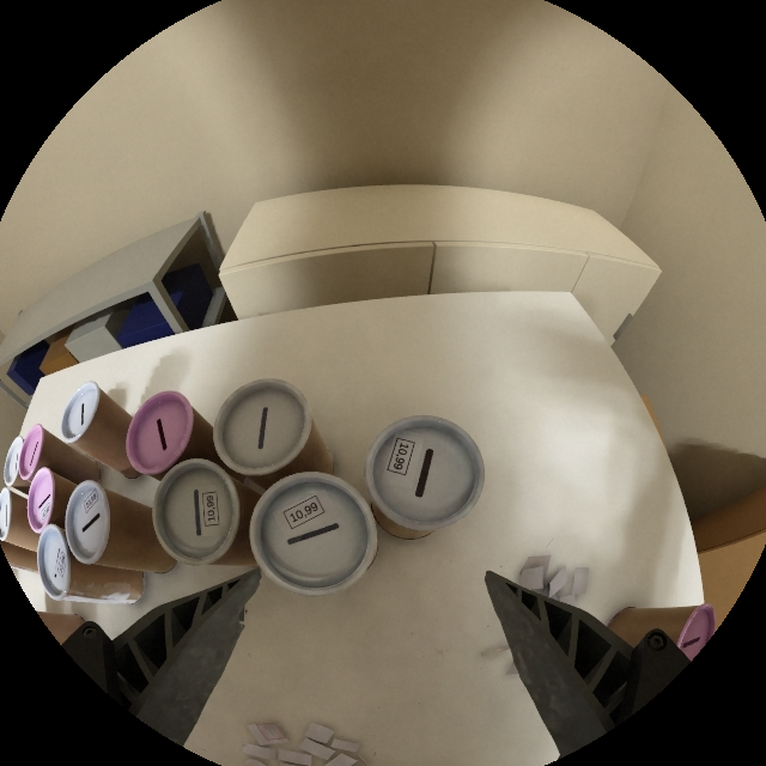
1. Give the horizontal offset in the image from the fingertips to the point at <317, 504>.
Left: 1.3 in.
2. How far is the point at <345, 621> from the end of the gripper fingers?
6.7 in.
3. tool tip to the point at <399, 442>, in tool frame
Right: 0.6 in, up: 0.9 in, forward: 3.8 in.
4. How far ahead of the fingertips, in the direction they point, is the point at <317, 504>?
2.7 in.
